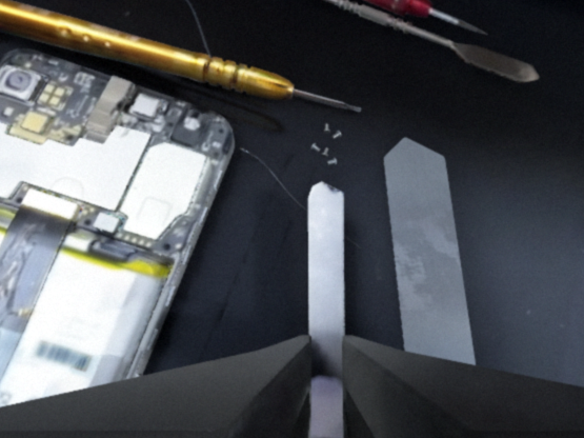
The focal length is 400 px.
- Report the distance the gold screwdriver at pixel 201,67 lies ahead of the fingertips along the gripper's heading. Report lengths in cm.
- 3.8 centimeters.
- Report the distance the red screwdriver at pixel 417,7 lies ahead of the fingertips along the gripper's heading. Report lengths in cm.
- 6.0 centimeters.
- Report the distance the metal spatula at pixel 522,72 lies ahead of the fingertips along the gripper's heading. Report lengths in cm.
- 5.9 centimeters.
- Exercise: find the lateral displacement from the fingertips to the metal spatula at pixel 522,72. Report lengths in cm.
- Right 6.8 centimeters.
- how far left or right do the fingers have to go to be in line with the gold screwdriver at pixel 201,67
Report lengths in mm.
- Left 37 millimeters.
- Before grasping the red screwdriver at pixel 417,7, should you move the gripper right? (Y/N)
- Y.
